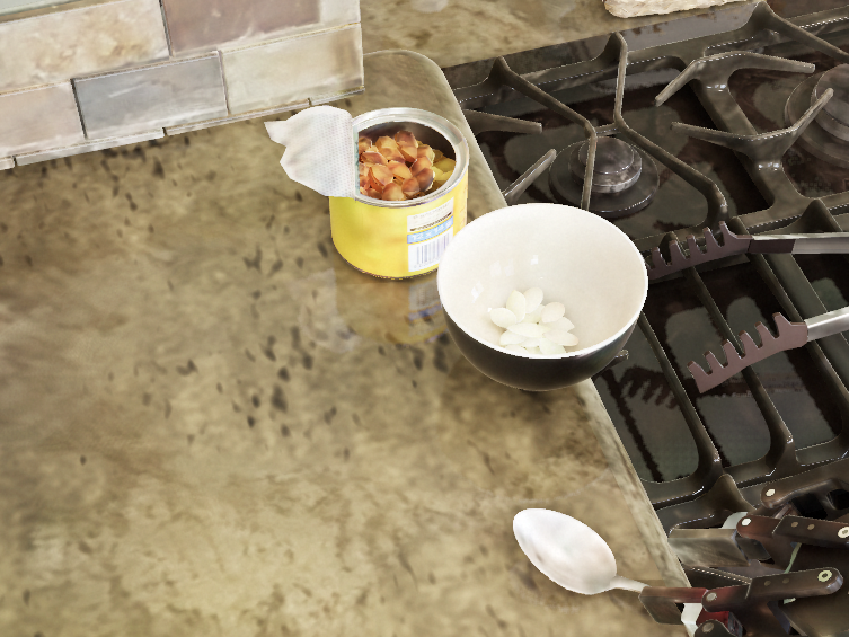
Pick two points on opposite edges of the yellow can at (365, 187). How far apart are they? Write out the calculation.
True size: about 9.7 cm
Endpoints: (364, 272), (366, 113)
Size in the image = sqrt((366 - 364)^2 + (272 - 113)^2) = 159 px
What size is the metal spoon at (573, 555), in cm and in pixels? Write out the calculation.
True size: about 6.0 cm
Endpoints: (520, 511), (612, 588)
Size in the image = sqrt((612 - 520)^2 + (588 - 511)^2) = 120 px
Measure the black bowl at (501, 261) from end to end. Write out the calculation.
True size: about 11.4 cm
Endpoints: (443, 315), (647, 275)
Size in the image = sqrt((647 - 443)^2 + (315 - 275)^2) = 208 px
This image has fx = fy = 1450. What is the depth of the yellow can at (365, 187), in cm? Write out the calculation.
Distance from the camera = focal length * true size / size in the image = 1450 * 9.7 / 159 = 88.5 cm
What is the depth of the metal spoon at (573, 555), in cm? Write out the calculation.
Distance from the camera = focal length * true size / size in the image = 1450 * 6.0 / 120 = 72.5 cm
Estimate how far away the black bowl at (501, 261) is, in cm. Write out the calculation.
Distance from the camera = focal length * true size / size in the image = 1450 * 11.4 / 208 = 79.5 cm
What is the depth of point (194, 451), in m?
0.806
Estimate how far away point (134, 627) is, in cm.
74.0
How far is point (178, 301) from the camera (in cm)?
87.6
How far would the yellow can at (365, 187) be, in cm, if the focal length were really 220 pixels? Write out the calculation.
Distance from the camera = focal length * true size / size in the image = 220 * 9.7 / 159 = 13.4 cm
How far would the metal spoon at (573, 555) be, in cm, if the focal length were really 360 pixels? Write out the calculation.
Distance from the camera = focal length * true size / size in the image = 360 * 6.0 / 120 = 18.0 cm
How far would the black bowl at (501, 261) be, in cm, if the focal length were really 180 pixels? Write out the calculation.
Distance from the camera = focal length * true size / size in the image = 180 * 11.4 / 208 = 9.9 cm
